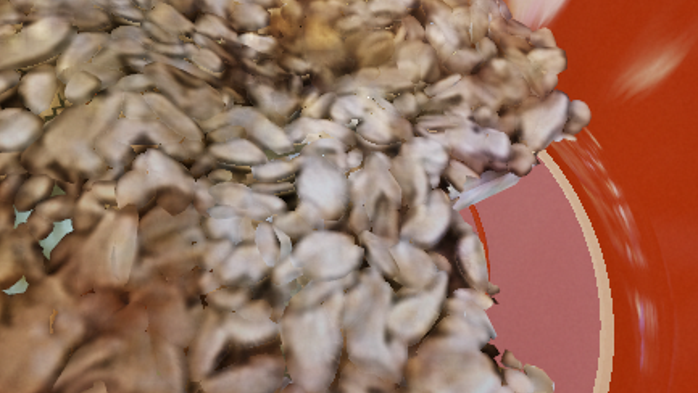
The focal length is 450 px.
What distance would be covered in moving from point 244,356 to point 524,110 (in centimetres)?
5.5

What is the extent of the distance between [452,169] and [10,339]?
58 millimetres

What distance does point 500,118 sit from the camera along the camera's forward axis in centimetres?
7.4

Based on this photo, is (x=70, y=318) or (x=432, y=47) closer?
(x=70, y=318)

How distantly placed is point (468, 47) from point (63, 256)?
6.6 centimetres

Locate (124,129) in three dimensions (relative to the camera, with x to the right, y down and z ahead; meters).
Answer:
(-0.027, -0.008, 0.051)

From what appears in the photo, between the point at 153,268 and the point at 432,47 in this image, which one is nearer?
the point at 153,268

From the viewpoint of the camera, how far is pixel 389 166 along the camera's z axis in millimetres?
65

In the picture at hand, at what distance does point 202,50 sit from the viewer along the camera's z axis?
2.57 inches

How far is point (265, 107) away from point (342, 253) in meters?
0.026

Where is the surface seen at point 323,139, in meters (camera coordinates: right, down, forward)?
(-0.004, -0.008, 0.064)

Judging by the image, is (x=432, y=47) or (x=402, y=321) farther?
(x=432, y=47)

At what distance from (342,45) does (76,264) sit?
0.052 meters

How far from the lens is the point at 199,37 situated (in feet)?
0.218

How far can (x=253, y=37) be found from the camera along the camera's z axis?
0.232 ft

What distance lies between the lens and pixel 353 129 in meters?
0.069

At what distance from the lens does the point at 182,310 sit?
0.159ft

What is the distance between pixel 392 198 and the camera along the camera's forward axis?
0.203 feet

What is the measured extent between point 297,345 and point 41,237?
3.1cm

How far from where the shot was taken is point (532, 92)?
2.95 inches

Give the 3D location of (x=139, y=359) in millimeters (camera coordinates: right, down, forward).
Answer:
(-22, 17, 46)
